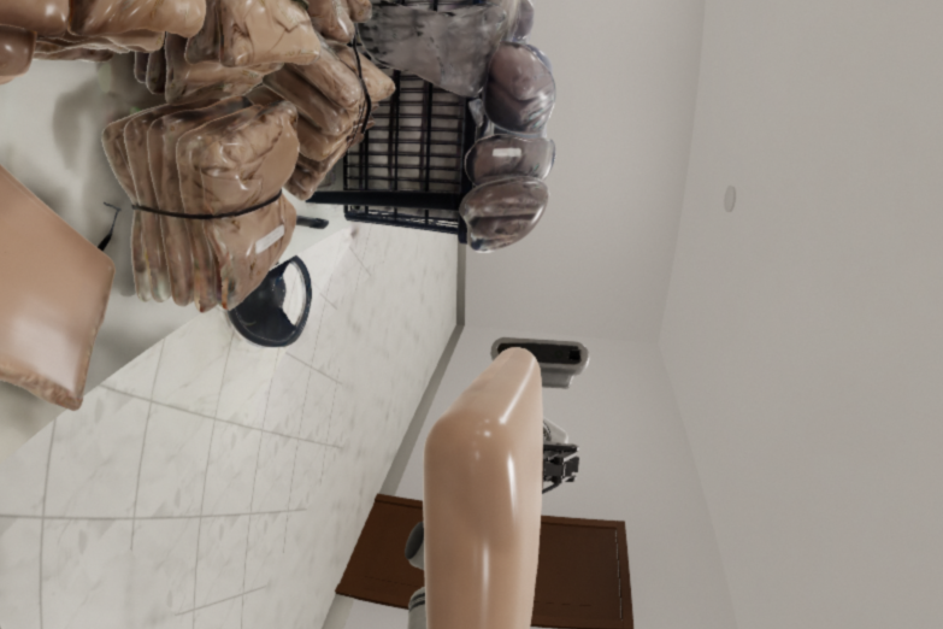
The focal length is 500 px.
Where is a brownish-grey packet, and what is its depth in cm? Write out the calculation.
Location: (506, 206)
Endpoints: (498, 179), (515, 243)
Span in the image = sqrt((515 - 498)^2 + (243 - 179)^2) = 66 px
Physical span: about 9.9 cm
Depth = focal length * physical span / span in the image = 500 * 9.9 / 66 = 75.0 cm
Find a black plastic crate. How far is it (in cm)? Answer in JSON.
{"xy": [428, 199], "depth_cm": 73.6}
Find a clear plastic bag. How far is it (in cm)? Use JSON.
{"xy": [432, 36], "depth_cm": 62.0}
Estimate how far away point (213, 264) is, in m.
0.391
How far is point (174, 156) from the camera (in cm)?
33.5
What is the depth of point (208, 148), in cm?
32.7
